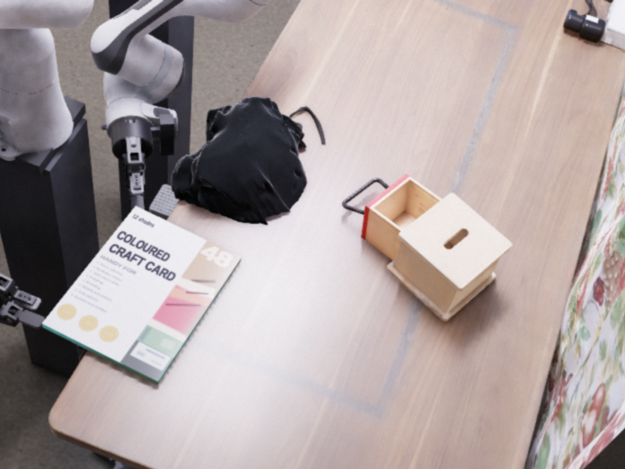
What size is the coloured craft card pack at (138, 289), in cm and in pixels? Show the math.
Physical span: about 21.8 cm
Edges: (93, 259), (195, 328)
Apparent span = sqrt((195 - 93)^2 + (328 - 259)^2) = 123 px
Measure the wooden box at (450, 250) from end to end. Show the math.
Physical span: about 18.5 cm
Edges: (412, 293), (481, 217)
Apparent span = sqrt((481 - 412)^2 + (293 - 217)^2) = 103 px
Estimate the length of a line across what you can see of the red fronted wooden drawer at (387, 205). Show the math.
Physical span: about 14.4 cm
Edges: (362, 238), (410, 177)
Apparent span = sqrt((410 - 362)^2 + (238 - 177)^2) = 78 px
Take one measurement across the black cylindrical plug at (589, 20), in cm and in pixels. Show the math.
Physical span: about 9.5 cm
Edges: (569, 10), (605, 28)
Apparent span = sqrt((605 - 569)^2 + (28 - 10)^2) = 40 px
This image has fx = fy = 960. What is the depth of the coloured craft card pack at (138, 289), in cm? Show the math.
Distance = focal length * physical span / apparent span = 960 * 21.8 / 123 = 170.1 cm
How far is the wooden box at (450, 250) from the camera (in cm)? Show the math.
Distance = focal length * physical span / apparent span = 960 * 18.5 / 103 = 172.4 cm
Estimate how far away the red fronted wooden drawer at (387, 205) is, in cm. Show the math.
Distance = focal length * physical span / apparent span = 960 * 14.4 / 78 = 177.2 cm
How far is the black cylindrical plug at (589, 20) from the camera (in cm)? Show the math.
Distance = focal length * physical span / apparent span = 960 * 9.5 / 40 = 228.0 cm
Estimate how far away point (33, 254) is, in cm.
200.5
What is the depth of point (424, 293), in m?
1.73
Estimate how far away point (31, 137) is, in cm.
170.5
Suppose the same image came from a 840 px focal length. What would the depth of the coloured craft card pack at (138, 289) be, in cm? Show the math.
Distance = focal length * physical span / apparent span = 840 * 21.8 / 123 = 148.9 cm
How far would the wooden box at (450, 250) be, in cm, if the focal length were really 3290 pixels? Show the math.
Distance = focal length * physical span / apparent span = 3290 * 18.5 / 103 = 590.9 cm
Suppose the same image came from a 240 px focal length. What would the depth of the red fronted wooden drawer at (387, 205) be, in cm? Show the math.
Distance = focal length * physical span / apparent span = 240 * 14.4 / 78 = 44.3 cm
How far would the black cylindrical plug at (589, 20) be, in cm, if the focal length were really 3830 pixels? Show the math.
Distance = focal length * physical span / apparent span = 3830 * 9.5 / 40 = 909.6 cm
